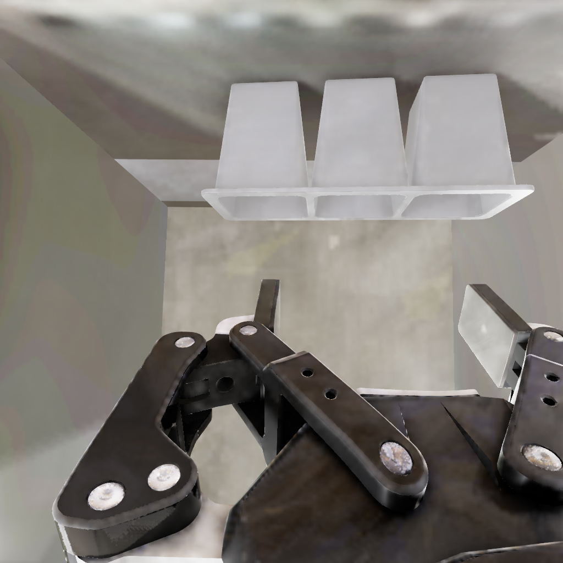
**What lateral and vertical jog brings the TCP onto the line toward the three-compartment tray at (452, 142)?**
1.4 inches right, 2.3 inches up

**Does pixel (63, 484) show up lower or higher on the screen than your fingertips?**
lower

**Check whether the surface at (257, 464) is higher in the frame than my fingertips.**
no

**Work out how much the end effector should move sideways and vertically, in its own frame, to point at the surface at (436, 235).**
4.4 inches right, 1.8 inches down

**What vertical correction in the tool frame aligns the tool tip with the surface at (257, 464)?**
9.4 inches down

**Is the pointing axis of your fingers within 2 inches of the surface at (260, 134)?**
no

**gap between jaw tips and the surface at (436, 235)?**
10.3 inches

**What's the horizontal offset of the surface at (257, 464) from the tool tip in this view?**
2.4 inches left

